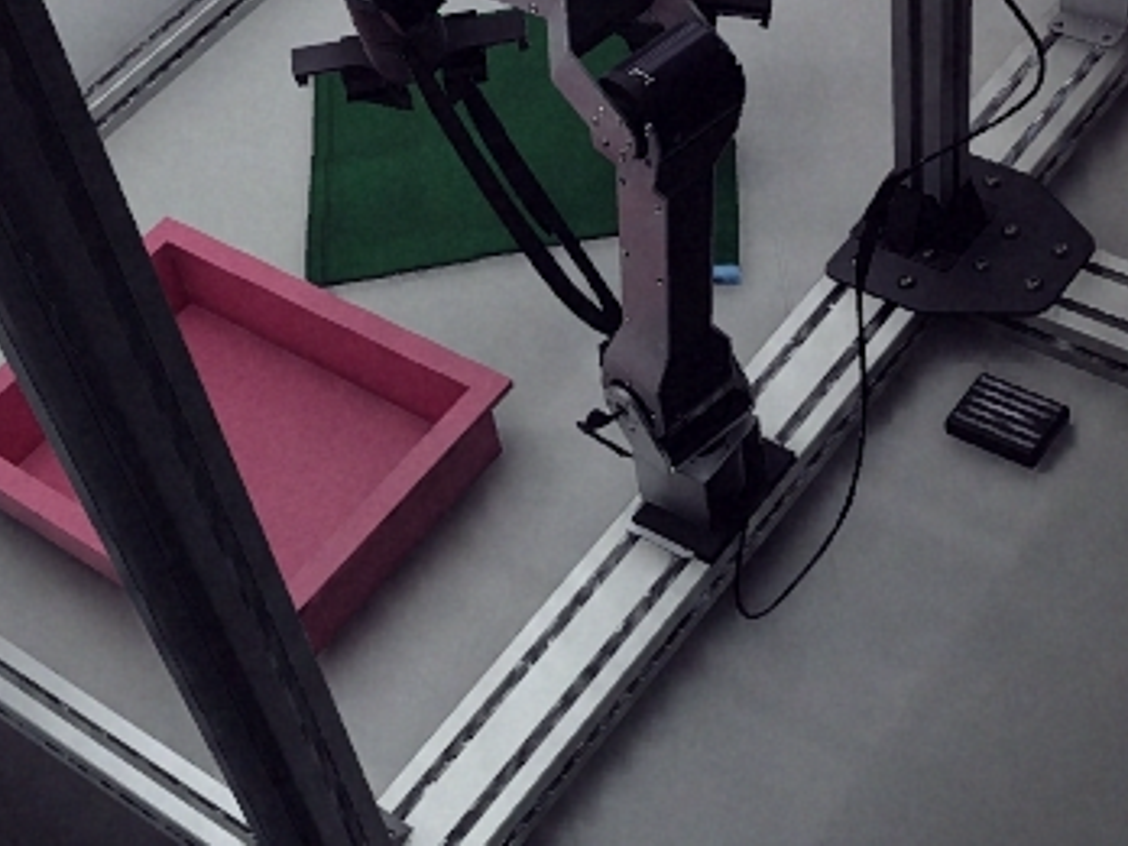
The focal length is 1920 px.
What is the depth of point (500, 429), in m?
1.453
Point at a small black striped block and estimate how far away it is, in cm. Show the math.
Location: (990, 400)
Edge pixels: (959, 400), (1056, 440)
Apparent span = sqrt((1056 - 959)^2 + (440 - 400)^2) = 105 px
Physical span: about 7.1 cm
Distance = focal length * physical span / apparent span = 1920 * 7.1 / 105 = 129.8 cm
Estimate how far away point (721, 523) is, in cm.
129.2
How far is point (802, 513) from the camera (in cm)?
134.4
